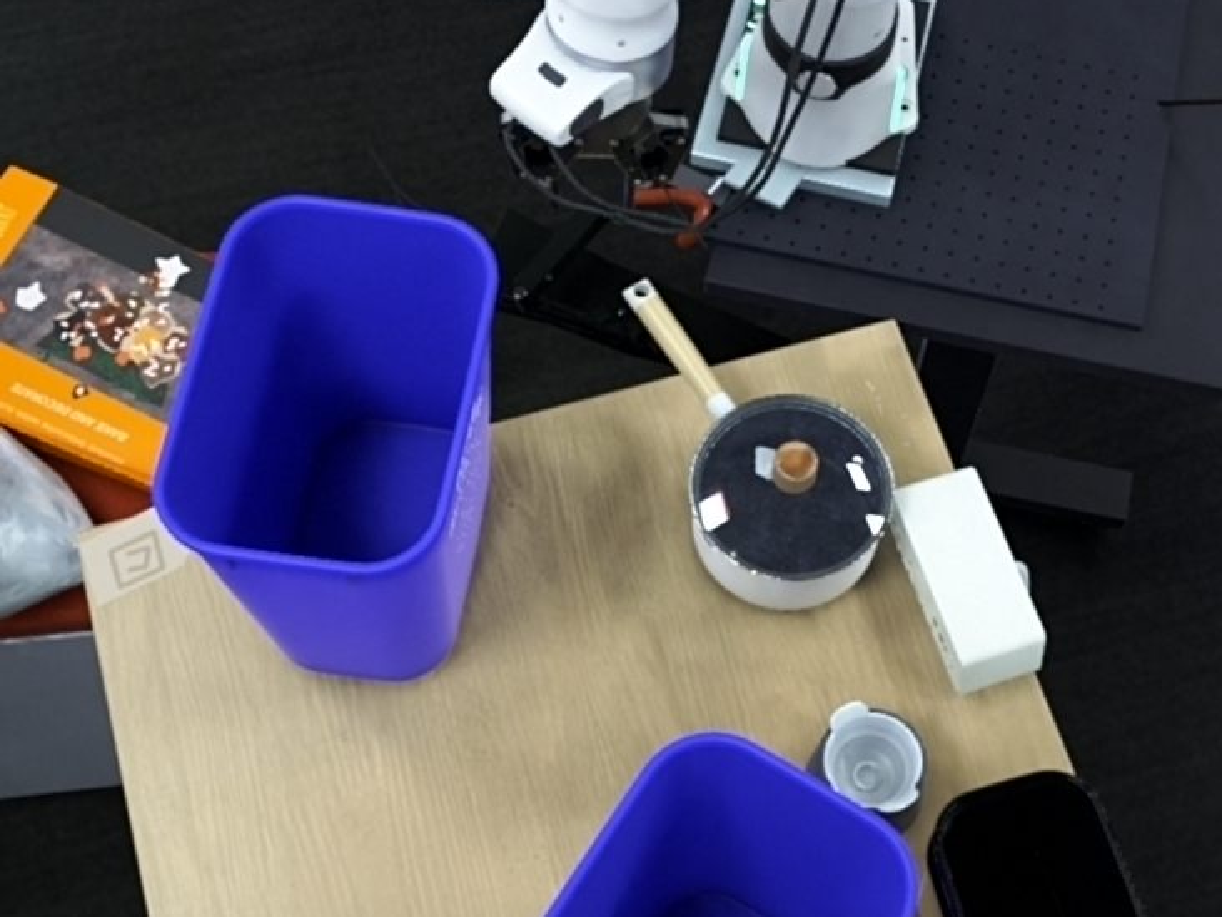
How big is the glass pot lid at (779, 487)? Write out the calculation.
Actual span ≈ 17.1 cm
Edges: (687, 487), (894, 487)
Apparent span = 894 - 687 = 207 px
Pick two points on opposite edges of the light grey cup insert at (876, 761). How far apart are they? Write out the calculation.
Actual span ≈ 7.6 cm
Edges: (829, 738), (916, 781)
Apparent span = √((916 - 829)² + (781 - 738)²) = 97 px
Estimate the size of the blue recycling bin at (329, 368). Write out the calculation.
Actual span ≈ 35.9 cm
Edges: (287, 657), (373, 205)
Apparent span = √((373 - 287)² + (657 - 205)²) = 460 px
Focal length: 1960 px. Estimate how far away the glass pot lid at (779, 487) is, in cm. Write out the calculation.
Depth = focal length · actual span / apparent span = 1960 · 17.1 / 207 = 161.9 cm
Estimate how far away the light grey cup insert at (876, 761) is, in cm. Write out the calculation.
Depth = focal length · actual span / apparent span = 1960 · 7.6 / 97 = 153.6 cm
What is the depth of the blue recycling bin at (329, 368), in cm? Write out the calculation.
Depth = focal length · actual span / apparent span = 1960 · 35.9 / 460 = 153.0 cm
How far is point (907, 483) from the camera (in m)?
1.723
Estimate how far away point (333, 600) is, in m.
1.397
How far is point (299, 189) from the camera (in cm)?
263.9
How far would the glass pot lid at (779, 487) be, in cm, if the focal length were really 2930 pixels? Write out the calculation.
Depth = focal length · actual span / apparent span = 2930 · 17.1 / 207 = 242.0 cm
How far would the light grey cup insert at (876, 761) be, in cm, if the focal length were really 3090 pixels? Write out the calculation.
Depth = focal length · actual span / apparent span = 3090 · 7.6 / 97 = 242.1 cm
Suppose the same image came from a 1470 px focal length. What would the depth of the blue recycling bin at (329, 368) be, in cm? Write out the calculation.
Depth = focal length · actual span / apparent span = 1470 · 35.9 / 460 = 114.7 cm
